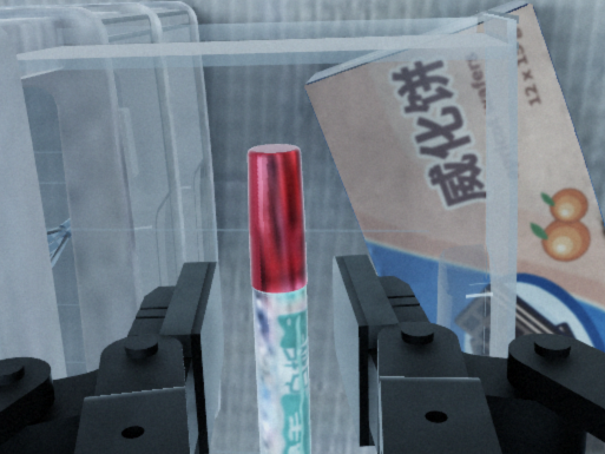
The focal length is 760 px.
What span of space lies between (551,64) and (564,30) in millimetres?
48

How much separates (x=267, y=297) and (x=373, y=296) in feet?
0.31

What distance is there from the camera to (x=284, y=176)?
0.21 m

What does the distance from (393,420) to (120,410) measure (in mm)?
31

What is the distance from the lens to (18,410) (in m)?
0.10

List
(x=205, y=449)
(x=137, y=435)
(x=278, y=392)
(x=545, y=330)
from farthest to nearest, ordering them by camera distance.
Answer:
(x=545, y=330) > (x=278, y=392) > (x=205, y=449) > (x=137, y=435)

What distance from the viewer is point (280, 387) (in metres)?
0.23

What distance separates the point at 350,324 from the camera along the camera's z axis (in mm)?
132

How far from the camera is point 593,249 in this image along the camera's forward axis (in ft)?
1.04

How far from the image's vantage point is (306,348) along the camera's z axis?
0.23 metres

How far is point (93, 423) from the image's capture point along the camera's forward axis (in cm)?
8.6

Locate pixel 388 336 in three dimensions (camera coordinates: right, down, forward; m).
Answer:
(0.013, 0.017, 0.116)

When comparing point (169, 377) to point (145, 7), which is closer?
point (169, 377)

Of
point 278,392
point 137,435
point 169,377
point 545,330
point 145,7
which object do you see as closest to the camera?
point 137,435

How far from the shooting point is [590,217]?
12.36 inches

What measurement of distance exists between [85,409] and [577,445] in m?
0.07

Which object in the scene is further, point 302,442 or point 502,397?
point 302,442

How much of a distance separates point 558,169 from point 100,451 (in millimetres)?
265

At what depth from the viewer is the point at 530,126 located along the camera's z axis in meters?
0.30

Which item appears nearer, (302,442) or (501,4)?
(302,442)

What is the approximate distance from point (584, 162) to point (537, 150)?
0.063 feet

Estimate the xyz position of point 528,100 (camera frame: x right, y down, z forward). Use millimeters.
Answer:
(89, -50, 302)

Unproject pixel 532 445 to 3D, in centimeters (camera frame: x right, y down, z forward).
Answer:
(3.2, 3.1, 10.9)
